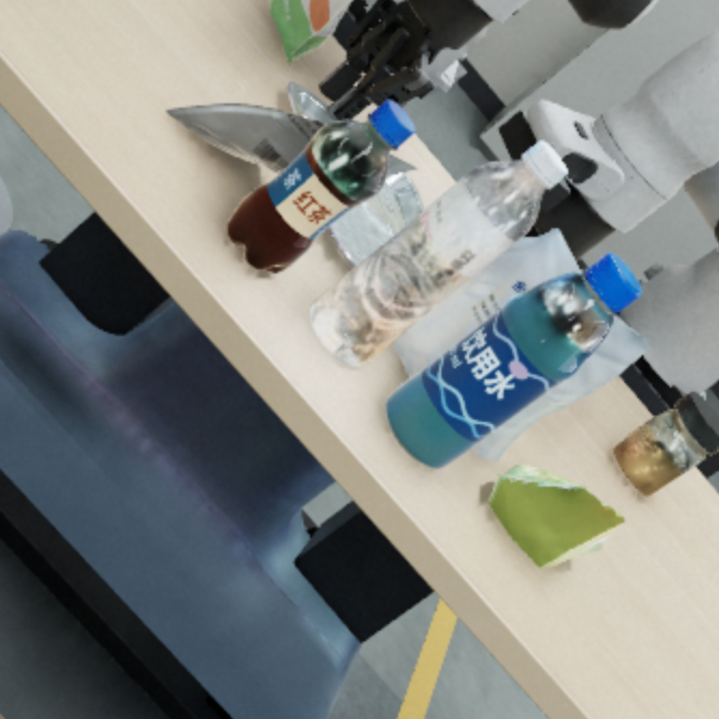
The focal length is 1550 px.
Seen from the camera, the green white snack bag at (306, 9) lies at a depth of 1.50 m.
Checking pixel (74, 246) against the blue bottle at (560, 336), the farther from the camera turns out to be pixel (74, 246).
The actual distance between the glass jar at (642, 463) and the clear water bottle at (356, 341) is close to 0.47 m.
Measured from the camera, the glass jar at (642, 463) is 1.50 m away.
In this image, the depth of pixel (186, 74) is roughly 1.27 m.
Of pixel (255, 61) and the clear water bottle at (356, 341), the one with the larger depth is pixel (255, 61).
